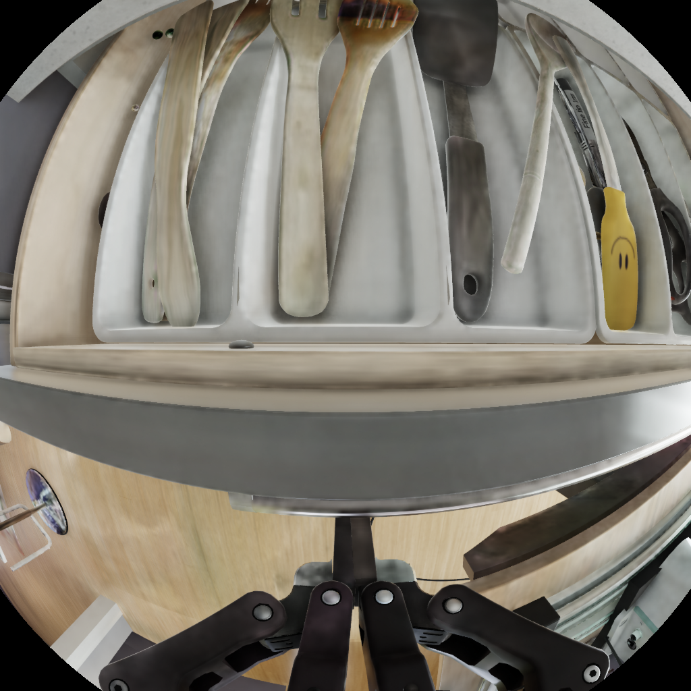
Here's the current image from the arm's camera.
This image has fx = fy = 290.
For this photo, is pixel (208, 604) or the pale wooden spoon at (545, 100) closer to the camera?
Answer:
The pale wooden spoon at (545, 100)
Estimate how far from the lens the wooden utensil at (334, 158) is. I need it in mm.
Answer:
141 mm
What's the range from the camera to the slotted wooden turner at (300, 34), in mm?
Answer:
117 mm
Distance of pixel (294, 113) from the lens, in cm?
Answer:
12.9 cm
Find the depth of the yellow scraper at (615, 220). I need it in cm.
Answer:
12.7 cm
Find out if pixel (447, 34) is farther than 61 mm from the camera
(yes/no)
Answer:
Yes
